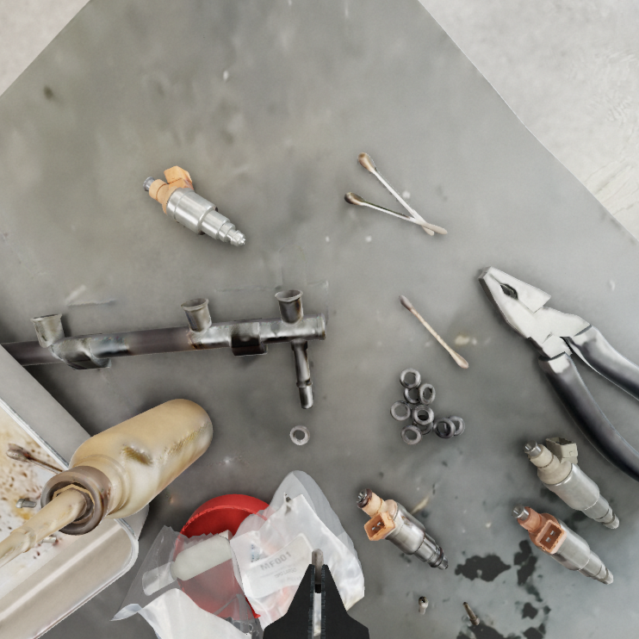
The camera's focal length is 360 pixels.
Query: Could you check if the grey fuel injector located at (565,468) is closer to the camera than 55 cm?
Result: Yep.
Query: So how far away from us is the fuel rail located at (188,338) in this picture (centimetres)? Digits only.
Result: 24.7
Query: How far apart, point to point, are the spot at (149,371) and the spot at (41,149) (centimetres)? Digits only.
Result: 18.0
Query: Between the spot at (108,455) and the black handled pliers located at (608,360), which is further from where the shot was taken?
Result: black handled pliers located at (608,360)
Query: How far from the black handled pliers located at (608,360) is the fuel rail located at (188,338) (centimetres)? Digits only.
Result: 27.1
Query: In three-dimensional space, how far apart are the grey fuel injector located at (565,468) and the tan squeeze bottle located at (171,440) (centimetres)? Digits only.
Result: 24.6
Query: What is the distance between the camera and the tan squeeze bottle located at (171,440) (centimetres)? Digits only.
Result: 21.5
